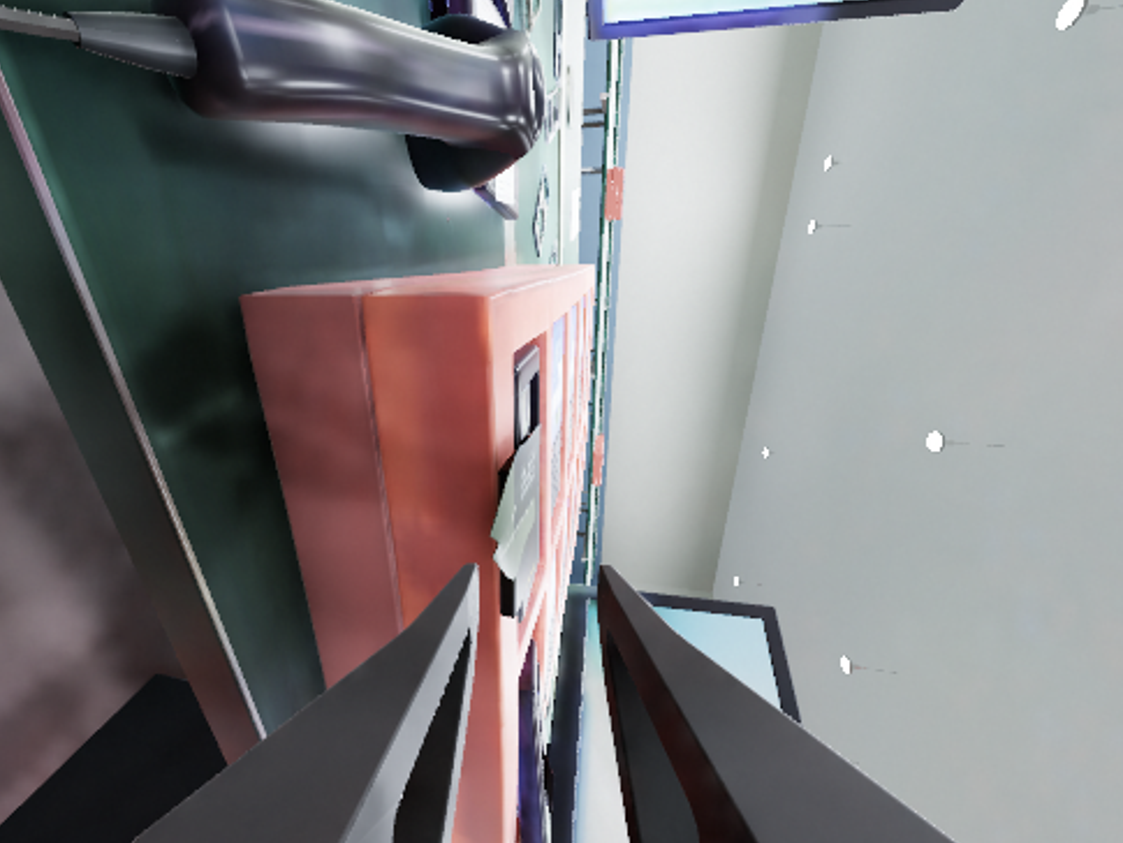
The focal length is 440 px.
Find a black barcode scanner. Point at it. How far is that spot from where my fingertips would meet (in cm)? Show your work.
Where the fingertips would meet: pixel (538, 584), depth ~ 11.2 cm
Black barcode scanner: pixel (272, 45), depth ~ 9.7 cm
Forward = object depth - fingertip depth = 9.7 - 11.2 = -1.5 cm
Right of the fingertips ~ -6.0 cm
Down from the fingertips ~ -12.5 cm
Distance = sqrt(forward**2 + right**2 + down**2) = sqrt((-1.5)**2 + (-6.0)**2 + (-12.5)**2) = 13.9 cm
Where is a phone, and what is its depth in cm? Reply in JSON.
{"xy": [533, 800], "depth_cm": 20.2}
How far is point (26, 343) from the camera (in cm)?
67.1
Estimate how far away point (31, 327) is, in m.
0.098
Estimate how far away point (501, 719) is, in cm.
16.2
